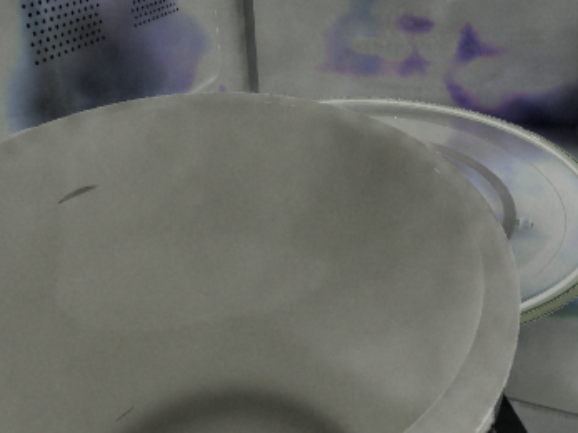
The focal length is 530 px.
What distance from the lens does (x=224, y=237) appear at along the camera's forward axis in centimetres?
12.0

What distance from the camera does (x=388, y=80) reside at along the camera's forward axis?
0.44 metres

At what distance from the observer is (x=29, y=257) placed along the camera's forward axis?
96 mm

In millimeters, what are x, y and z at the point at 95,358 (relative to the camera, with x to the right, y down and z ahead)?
(-42, 29, 122)

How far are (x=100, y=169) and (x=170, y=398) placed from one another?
0.07 m

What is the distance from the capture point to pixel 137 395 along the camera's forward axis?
5.44 inches

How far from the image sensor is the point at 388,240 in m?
0.10

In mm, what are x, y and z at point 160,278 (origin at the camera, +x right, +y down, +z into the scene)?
(-29, 13, 123)

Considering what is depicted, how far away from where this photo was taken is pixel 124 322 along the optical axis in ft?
0.41

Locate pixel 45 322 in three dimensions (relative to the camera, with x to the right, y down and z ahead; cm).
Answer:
(-4.6, 1.9, 10.5)

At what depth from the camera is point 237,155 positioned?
108mm

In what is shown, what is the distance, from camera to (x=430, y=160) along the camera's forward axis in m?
0.08

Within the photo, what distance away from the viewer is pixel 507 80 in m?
0.41

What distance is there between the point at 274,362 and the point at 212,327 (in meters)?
0.02
